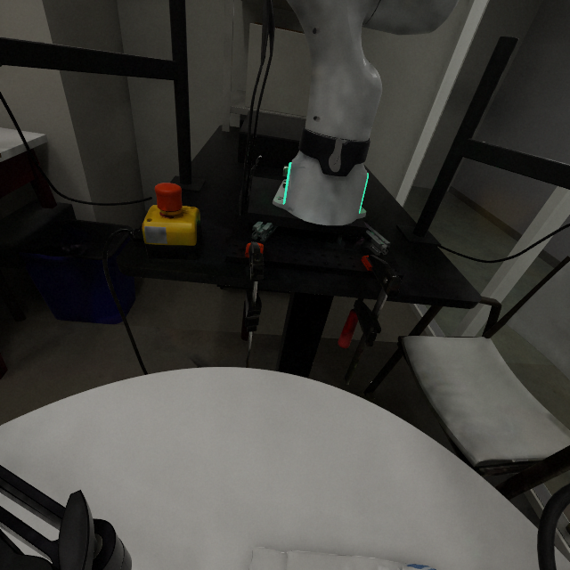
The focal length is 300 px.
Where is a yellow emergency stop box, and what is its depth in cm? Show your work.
Location: (162, 228)
Edges: (164, 258), (166, 211)
Span in the image = √((166 − 164)² + (258 − 211)²) = 47 px
True span ≈ 7.2 cm
Distance from the camera = focal length × true span / span in the image = 300 × 7.2 / 47 = 46.0 cm
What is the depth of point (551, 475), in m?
0.648
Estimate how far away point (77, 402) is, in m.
0.415
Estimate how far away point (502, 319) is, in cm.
106.9
